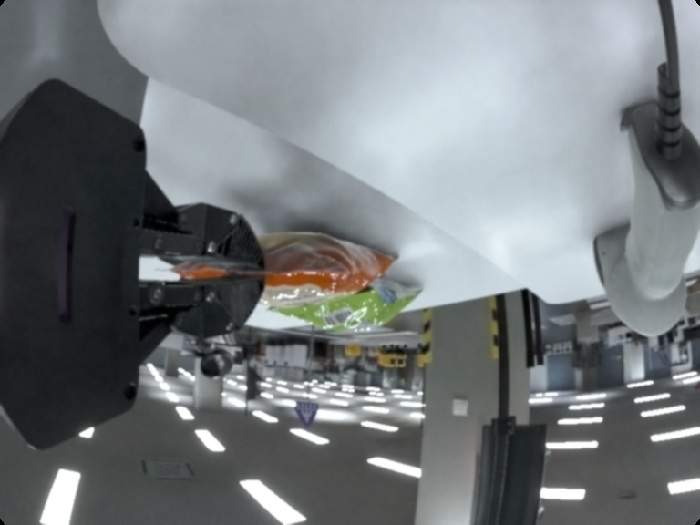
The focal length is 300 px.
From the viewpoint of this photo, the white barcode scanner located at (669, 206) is 0.06 m away.
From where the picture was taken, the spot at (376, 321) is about 0.38 m away.
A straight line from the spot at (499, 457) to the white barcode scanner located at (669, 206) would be 1.43 m long.
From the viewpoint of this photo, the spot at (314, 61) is 0.08 m away.
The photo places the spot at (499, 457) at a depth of 1.03 m.
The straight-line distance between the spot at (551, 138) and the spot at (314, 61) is 0.10 m.
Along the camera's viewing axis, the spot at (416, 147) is 0.12 m out.
